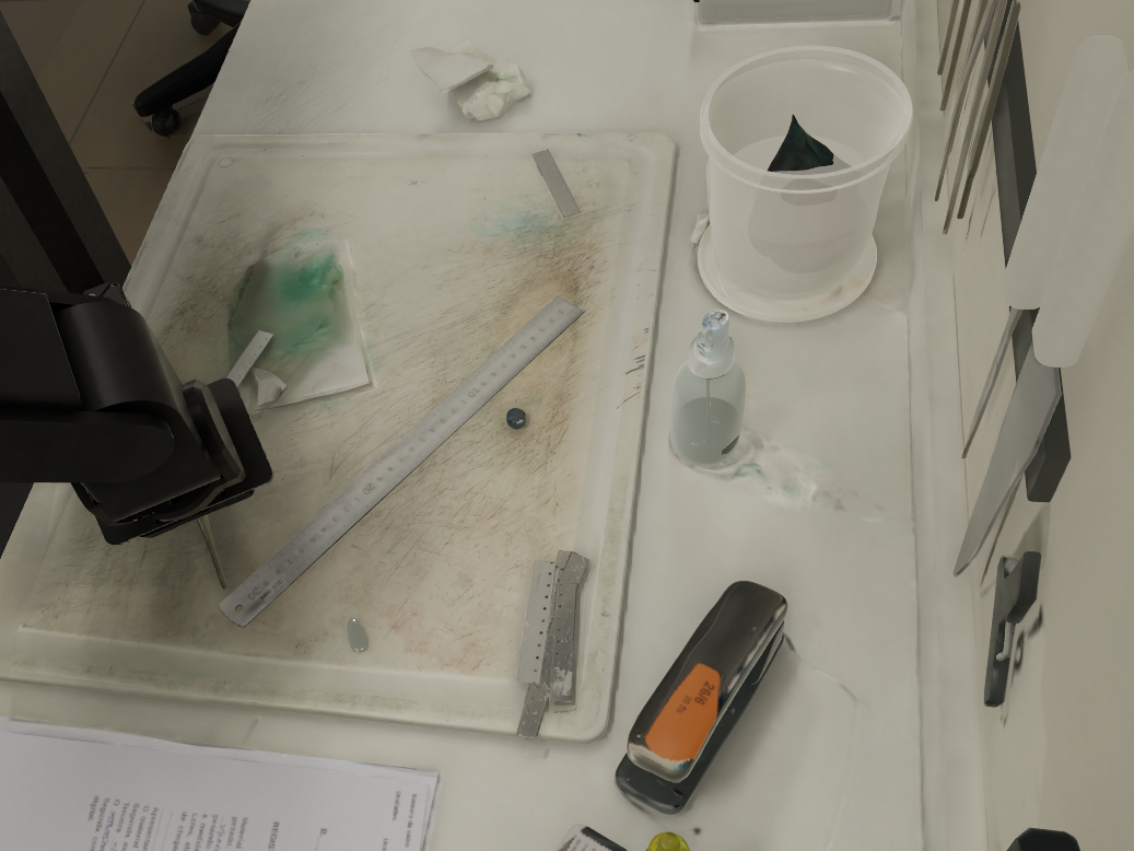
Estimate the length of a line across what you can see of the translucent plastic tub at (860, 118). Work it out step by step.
Physical size ≈ 16.0 cm
Opposite edges: (742, 288), (832, 47)
Size in the image = √((832 − 742)² + (288 − 47)²) = 257 px
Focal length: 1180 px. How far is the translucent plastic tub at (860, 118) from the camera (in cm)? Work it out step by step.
Depth = focal length × physical size ÷ size in the image = 1180 × 16.0 ÷ 257 = 73.5 cm
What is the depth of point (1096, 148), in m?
0.420
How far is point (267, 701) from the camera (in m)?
0.690
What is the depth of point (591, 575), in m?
0.706
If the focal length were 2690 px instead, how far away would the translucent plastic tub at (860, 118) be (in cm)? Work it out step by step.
Depth = focal length × physical size ÷ size in the image = 2690 × 16.0 ÷ 257 = 167.5 cm
